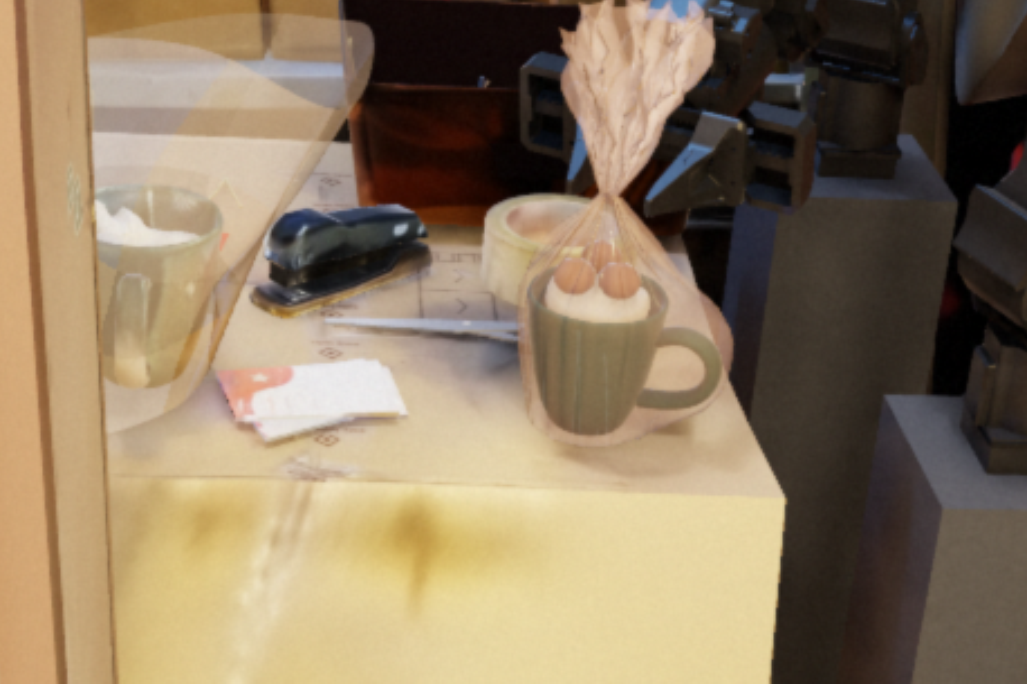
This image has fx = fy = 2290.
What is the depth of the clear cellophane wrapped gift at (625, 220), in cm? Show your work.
Actual span ≈ 25.7 cm
Edge pixels: (625, 6), (625, 444)
Span in pixels = 444 − 6 = 438 px
Distance from the camera = focal length × actual span / span in pixels = 2290 × 25.7 / 438 = 134.4 cm
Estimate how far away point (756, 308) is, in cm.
181.4
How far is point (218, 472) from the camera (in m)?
1.306
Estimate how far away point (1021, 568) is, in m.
1.354
